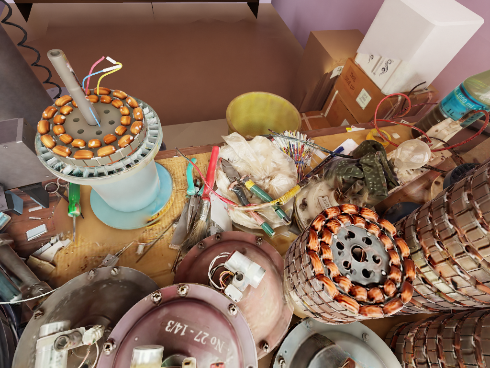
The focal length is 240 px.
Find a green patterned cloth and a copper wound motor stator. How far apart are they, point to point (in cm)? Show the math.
Green patterned cloth: at (373, 156), depth ≈ 38.9 cm
Copper wound motor stator: at (84, 134), depth ≈ 29.5 cm
Gap across the image ≈ 40.5 cm
Depth gap = 38.9 − 29.5 = 9.4 cm
Total distance = √(gap across the image² + depth gap²) = √(40.5² + 9.4²) = 41.6 cm
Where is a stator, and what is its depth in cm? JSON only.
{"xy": [337, 267], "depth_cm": 25.0}
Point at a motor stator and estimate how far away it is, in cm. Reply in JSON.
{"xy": [428, 273], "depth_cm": 26.4}
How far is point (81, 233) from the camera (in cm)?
41.5
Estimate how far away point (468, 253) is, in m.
0.22
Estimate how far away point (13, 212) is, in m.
0.40
